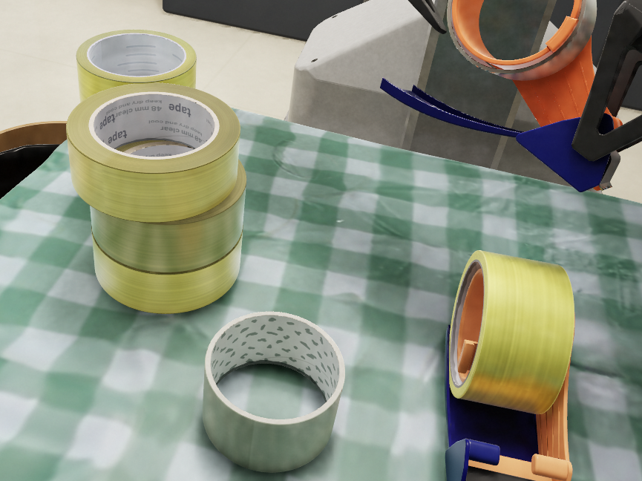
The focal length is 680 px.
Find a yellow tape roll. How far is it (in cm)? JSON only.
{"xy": [510, 361], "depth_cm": 38.9}
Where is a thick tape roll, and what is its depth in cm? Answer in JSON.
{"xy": [200, 191], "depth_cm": 43.3}
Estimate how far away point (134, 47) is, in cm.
56.7
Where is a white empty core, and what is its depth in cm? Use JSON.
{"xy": [328, 375], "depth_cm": 42.5}
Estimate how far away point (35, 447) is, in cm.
39.3
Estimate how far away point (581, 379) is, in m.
0.472
